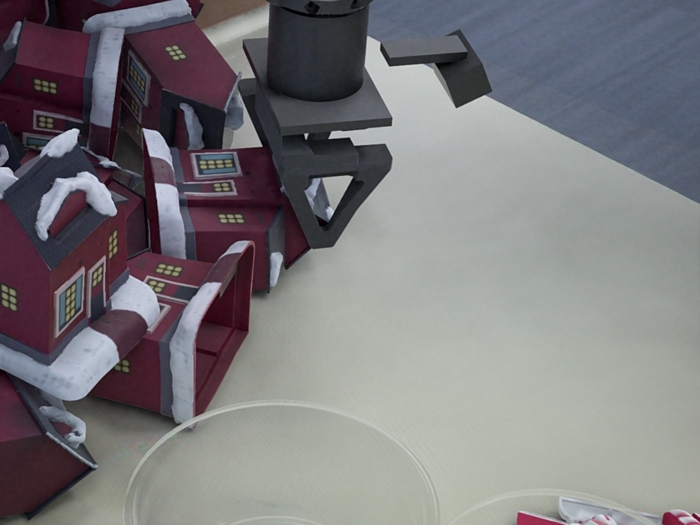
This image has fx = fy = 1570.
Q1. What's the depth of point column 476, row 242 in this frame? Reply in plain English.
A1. Around 1005 mm.

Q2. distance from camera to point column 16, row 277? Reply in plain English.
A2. The camera is 757 mm from point column 16, row 277.

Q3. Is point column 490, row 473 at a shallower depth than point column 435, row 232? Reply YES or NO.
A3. YES

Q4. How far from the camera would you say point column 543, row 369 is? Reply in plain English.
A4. It's roughly 909 mm from the lens.

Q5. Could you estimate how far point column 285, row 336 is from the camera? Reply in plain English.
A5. I'd say 918 mm.

